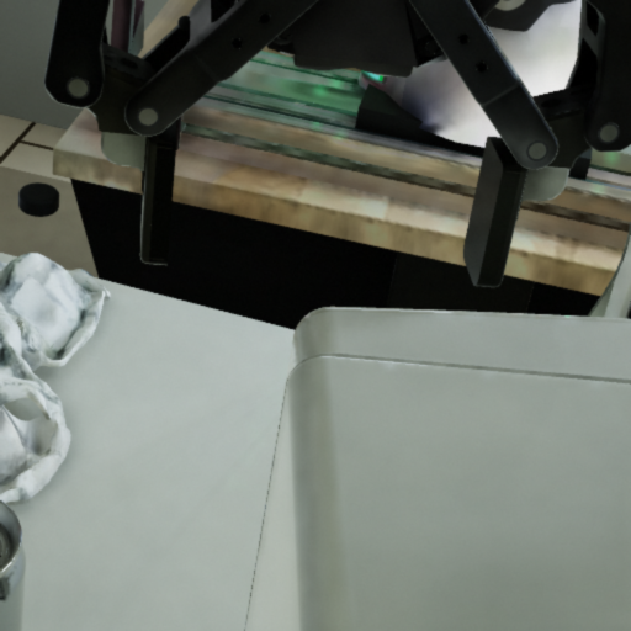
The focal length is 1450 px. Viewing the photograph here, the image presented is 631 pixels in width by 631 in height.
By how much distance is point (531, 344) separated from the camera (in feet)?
1.190

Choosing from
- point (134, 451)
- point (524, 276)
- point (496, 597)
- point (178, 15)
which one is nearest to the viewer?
point (496, 597)

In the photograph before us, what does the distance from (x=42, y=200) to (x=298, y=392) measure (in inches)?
30.13

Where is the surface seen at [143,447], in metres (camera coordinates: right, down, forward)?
(-0.093, 0.072, 0.787)

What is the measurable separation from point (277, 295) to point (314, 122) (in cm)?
13.5

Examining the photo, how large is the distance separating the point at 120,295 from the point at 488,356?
57.4 centimetres

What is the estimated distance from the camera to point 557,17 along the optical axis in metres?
1.003

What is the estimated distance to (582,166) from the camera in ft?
3.391

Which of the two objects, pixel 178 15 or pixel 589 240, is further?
pixel 178 15

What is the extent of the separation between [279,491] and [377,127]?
73.2 cm

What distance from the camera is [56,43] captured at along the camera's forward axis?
0.354 m

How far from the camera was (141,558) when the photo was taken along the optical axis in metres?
0.716

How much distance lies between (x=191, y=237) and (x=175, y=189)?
0.050m

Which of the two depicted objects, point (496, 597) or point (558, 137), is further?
point (558, 137)

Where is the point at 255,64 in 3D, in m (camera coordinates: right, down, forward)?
(-0.046, -0.192, 1.112)

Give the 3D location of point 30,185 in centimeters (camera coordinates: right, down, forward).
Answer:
(-21.2, -9.7, 108.3)

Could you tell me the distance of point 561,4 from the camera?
999mm

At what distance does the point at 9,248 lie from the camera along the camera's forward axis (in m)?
2.313

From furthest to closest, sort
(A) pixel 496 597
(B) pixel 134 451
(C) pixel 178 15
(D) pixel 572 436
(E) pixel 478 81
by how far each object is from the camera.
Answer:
(C) pixel 178 15 → (B) pixel 134 451 → (E) pixel 478 81 → (D) pixel 572 436 → (A) pixel 496 597

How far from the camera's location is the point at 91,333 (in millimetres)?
855

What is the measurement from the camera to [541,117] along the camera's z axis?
376mm

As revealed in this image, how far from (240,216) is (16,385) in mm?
325

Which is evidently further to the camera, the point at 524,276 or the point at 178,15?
the point at 178,15
